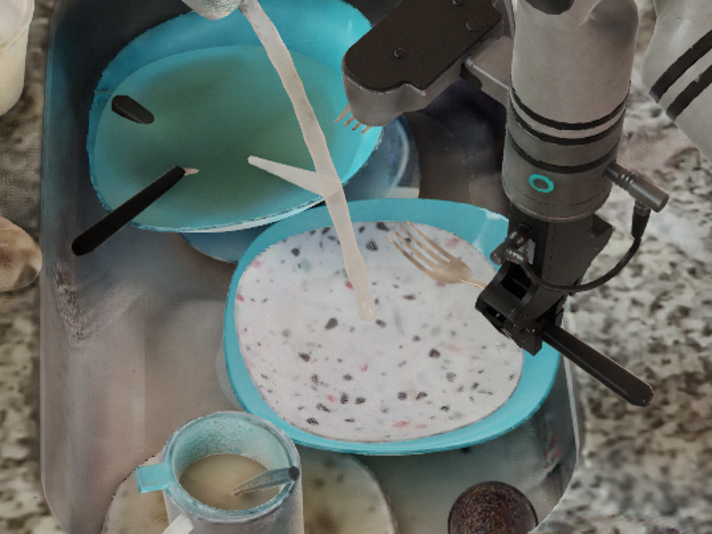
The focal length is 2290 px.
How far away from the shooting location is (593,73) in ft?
3.485

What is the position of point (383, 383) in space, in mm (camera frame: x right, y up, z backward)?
(17, -75, -1478)

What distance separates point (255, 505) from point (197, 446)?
5.1 cm

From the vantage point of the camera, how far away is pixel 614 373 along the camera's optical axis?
125.8 cm

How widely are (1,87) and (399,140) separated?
0.319 metres

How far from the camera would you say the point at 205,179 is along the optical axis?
5.135ft

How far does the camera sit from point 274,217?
1.517 m

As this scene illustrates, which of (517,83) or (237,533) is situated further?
(237,533)

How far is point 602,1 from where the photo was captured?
1060mm

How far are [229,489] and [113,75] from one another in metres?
0.399

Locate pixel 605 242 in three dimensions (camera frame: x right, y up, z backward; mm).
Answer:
(136, 13, -1257)

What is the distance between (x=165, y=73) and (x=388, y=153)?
17.1 centimetres

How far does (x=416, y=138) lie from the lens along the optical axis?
65.41 inches

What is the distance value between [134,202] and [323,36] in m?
0.201

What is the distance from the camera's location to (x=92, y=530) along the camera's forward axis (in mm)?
1433

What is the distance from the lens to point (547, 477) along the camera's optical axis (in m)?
1.455

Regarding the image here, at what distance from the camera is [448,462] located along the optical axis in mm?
1469

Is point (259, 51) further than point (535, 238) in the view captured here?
Yes

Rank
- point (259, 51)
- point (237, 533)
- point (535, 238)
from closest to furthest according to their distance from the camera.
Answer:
point (535, 238)
point (237, 533)
point (259, 51)

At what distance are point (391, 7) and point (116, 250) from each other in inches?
10.76

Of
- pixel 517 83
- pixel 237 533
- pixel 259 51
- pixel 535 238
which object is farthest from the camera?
pixel 259 51

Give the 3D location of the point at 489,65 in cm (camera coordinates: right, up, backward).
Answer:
(6.6, 9.9, -113.4)
